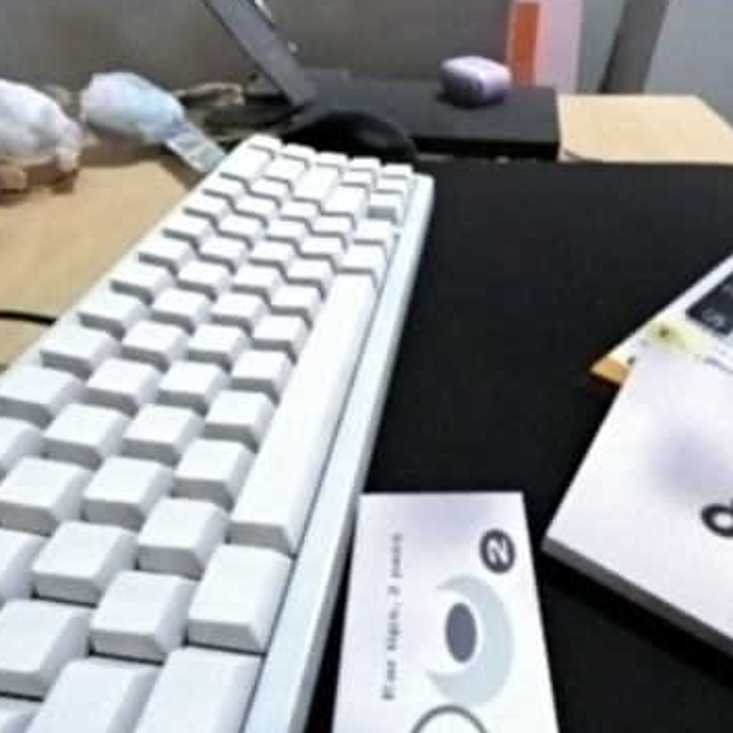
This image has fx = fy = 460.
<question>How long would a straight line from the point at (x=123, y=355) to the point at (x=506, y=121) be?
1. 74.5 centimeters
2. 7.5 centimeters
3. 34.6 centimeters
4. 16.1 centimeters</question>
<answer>3.</answer>
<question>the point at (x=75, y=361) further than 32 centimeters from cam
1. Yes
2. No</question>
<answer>2.</answer>
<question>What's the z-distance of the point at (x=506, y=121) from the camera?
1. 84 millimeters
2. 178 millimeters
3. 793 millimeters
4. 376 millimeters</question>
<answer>4.</answer>
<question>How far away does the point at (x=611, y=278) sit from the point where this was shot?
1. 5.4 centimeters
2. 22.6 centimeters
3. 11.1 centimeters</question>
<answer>2.</answer>
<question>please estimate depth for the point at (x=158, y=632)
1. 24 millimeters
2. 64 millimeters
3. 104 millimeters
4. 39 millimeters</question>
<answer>3.</answer>
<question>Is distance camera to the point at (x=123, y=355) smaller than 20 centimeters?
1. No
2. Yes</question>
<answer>2.</answer>
